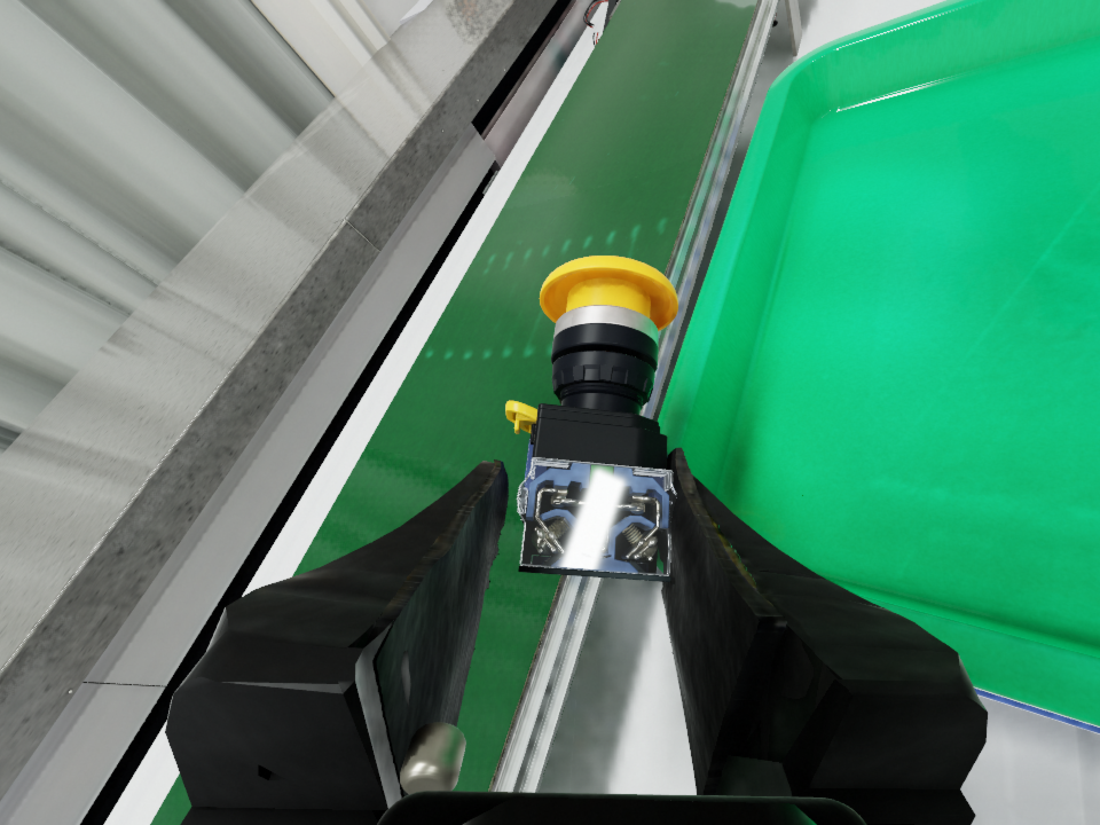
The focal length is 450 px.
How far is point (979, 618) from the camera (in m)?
0.124
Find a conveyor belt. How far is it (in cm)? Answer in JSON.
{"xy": [532, 709], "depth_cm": 13.3}
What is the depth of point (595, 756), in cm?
17.7
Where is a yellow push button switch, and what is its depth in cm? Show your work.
Location: (614, 484)
Edge pixels: (590, 576), (592, 255)
Size in the image = sqrt((592 - 590)**2 + (576 - 255)**2) = 321 px
Real size ~ 7.2 cm
Distance from the camera = focal length * real size / size in the image = 450 * 7.2 / 321 = 10.1 cm
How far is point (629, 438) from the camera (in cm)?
10.1
